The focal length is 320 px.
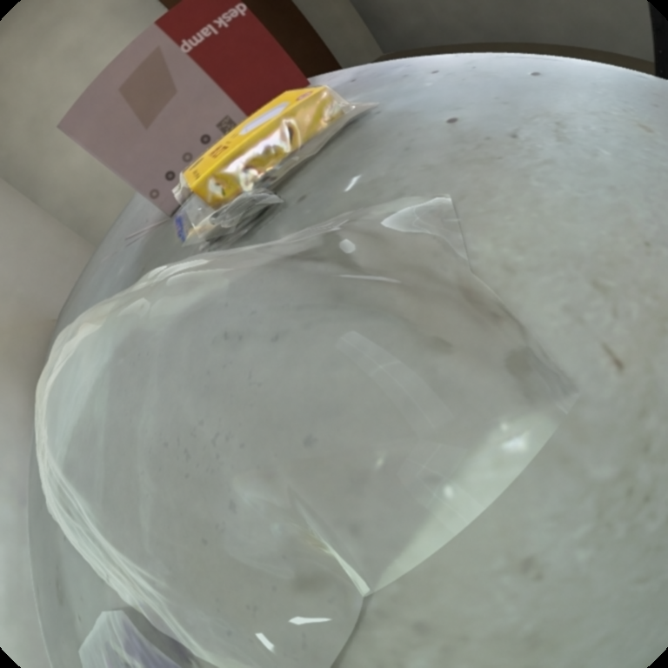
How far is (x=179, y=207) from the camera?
360 mm

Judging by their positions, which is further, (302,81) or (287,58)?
(302,81)

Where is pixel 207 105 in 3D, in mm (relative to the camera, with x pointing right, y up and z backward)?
(-154, 278, -292)

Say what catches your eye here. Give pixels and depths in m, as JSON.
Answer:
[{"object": "large clear plastic bag", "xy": [355, 359], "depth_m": 0.040}, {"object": "yellow box", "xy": [203, 191], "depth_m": 0.209}, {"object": "small clear plastic bag", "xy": [230, 213], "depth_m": 0.185}]

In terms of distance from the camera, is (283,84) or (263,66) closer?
(263,66)

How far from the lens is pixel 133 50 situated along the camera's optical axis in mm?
201

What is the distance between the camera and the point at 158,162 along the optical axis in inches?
12.16

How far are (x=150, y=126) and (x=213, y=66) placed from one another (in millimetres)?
105

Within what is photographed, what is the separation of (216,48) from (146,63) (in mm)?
84

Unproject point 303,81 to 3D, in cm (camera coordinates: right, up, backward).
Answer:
(-4.1, 33.1, -32.0)

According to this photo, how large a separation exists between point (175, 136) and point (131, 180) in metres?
0.077

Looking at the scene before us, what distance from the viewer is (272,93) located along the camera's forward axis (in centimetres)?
31.7

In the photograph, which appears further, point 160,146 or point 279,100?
point 160,146

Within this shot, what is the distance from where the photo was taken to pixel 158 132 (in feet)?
0.936

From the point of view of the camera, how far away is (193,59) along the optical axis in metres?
0.244

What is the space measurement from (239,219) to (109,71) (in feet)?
0.988

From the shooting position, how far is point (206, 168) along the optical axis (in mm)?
216

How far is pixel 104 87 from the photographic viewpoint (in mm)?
213
